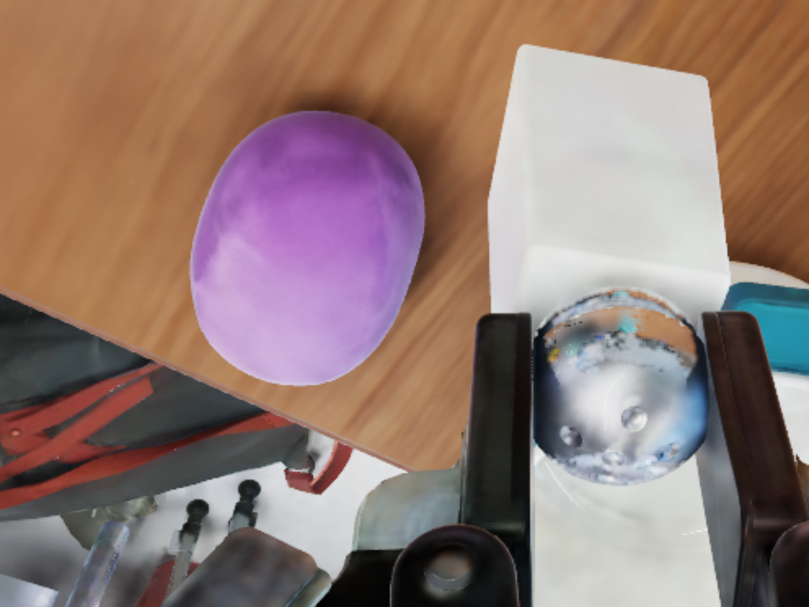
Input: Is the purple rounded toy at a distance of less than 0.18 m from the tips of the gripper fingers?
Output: Yes
